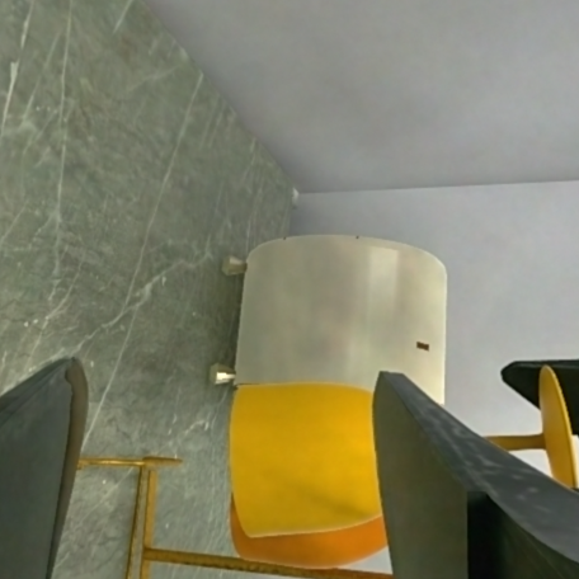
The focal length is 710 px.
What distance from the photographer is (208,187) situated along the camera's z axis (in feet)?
2.708

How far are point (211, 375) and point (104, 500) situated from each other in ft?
0.703

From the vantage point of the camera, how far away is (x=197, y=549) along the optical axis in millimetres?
812

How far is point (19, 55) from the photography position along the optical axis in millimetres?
521

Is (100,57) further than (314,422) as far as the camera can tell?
Yes

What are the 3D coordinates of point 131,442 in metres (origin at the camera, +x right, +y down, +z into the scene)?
(-0.150, 0.144, 0.679)

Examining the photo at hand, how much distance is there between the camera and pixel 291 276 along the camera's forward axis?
0.777 m

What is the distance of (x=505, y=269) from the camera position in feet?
3.364

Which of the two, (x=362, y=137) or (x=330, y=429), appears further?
(x=362, y=137)

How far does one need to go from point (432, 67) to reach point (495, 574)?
2.481 ft

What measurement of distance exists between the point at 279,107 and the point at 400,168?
23.1 cm

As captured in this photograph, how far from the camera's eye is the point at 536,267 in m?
1.012

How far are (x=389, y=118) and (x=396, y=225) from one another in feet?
0.766

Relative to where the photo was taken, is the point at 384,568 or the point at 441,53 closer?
the point at 441,53

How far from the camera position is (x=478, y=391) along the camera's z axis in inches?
39.26

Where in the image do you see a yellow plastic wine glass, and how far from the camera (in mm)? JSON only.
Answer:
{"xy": [309, 475], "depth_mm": 365}

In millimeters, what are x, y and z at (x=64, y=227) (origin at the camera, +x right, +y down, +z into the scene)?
(-186, -51, 576)

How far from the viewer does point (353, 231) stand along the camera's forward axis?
3.664 feet
